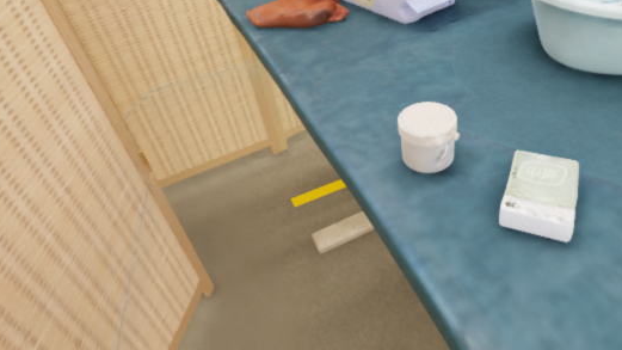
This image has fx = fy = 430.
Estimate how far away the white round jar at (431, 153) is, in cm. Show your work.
Actual span ≈ 4.7 cm
Edges: (402, 156), (453, 151)
Span in the image = sqrt((453 - 402)^2 + (156 - 151)^2) = 51 px
Distance from the camera = focal length * actual span / span in the image = 430 * 4.7 / 51 = 39.6 cm
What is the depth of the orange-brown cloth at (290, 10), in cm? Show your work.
Actual span ≈ 16.5 cm
Edges: (247, 15), (343, 6)
Span in the image = sqrt((343 - 247)^2 + (15 - 6)^2) = 96 px
Distance from the camera = focal length * actual span / span in the image = 430 * 16.5 / 96 = 73.9 cm
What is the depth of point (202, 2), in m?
1.31
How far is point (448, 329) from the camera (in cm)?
28.9
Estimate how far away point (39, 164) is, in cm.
70.9
